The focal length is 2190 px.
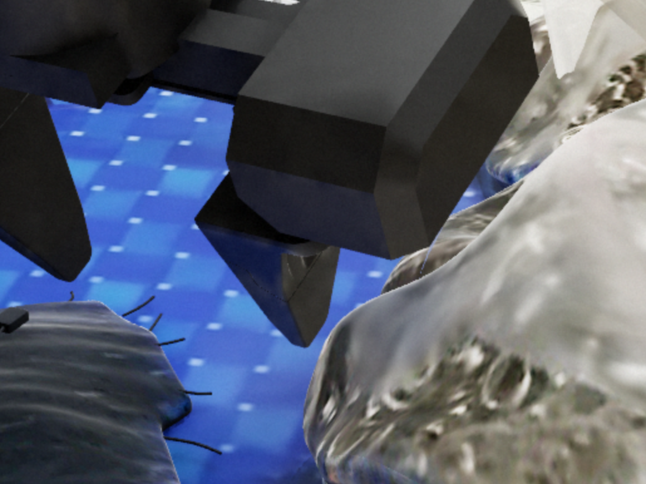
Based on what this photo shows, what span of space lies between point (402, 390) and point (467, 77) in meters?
0.156

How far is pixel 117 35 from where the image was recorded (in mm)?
439

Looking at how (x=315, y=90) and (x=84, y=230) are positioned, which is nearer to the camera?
(x=315, y=90)

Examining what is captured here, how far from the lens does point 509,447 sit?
0.522m

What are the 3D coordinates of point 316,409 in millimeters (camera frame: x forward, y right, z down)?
(593, -2, 45)

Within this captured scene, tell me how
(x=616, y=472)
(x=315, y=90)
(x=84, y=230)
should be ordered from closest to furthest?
1. (x=315, y=90)
2. (x=616, y=472)
3. (x=84, y=230)

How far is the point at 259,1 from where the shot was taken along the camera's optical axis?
0.464m

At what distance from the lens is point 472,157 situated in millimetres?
432

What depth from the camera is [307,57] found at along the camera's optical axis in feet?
1.405

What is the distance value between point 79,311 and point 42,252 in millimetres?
166

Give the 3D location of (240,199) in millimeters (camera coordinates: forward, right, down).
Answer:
(450, -17, -9)

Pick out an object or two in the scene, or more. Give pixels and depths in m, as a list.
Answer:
- small black box (10, 316): 0.660 m

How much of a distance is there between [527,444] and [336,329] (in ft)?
0.307

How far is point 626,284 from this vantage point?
54.1cm

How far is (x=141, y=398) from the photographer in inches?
25.12

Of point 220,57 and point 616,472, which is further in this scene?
point 616,472

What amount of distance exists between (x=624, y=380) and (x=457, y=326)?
0.189ft

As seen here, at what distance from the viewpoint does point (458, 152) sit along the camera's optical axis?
42.6 cm
